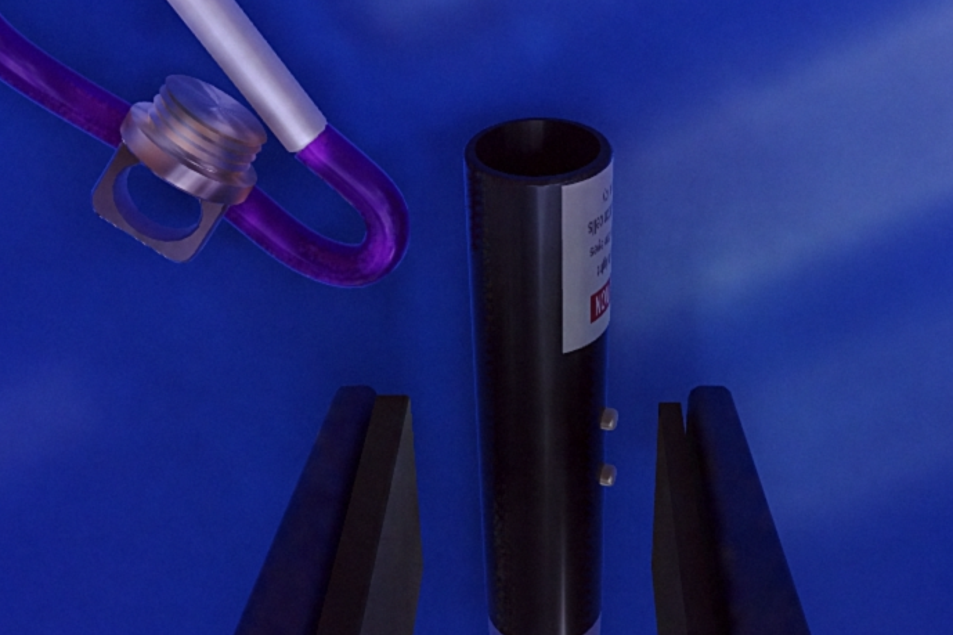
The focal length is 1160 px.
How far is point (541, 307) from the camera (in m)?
0.101
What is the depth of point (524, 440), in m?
0.108
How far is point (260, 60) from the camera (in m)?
0.098
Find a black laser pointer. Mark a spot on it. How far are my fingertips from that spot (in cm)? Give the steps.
Where the fingertips would meet: pixel (534, 482), depth ~ 11.3 cm
Black laser pointer: pixel (529, 197), depth ~ 9.5 cm
Forward = object depth - fingertip depth = 9.5 - 11.3 = -1.8 cm
Right of the fingertips ~ 0.0 cm
Down from the fingertips ~ -2.7 cm
Total distance = sqrt(forward**2 + right**2 + down**2) = sqrt((-1.8)**2 + 0.0**2 + (-2.7)**2) = 3.2 cm
